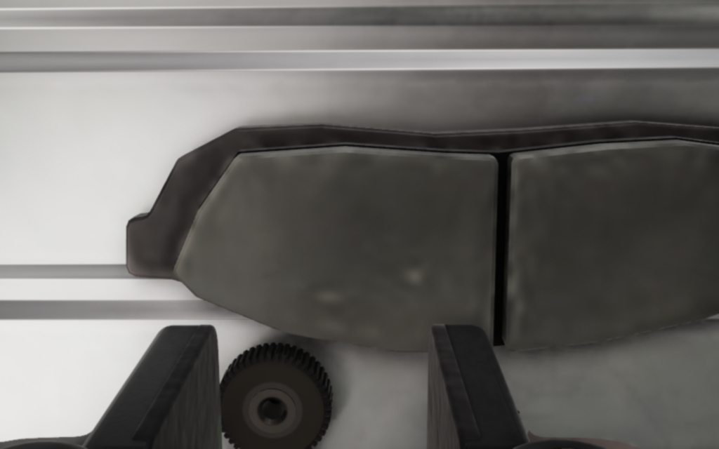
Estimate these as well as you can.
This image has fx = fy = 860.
Prompt: I'm trying to aim at the spot at (683, 10) — tell me the sideways and up/down shift. [centimeters] A rough figure will do. Don't use digits.
Response: Right six centimetres, up five centimetres.

Prompt: I'm trying to aim at the spot at (20, 271) — tell me the sideways and up/down shift. [centimeters] A rough figure will do. Don't use digits.
Response: Left six centimetres, up one centimetre.

Prompt: In the image, to point at the spot at (280, 247), up or down for the end effector?
Response: Up.

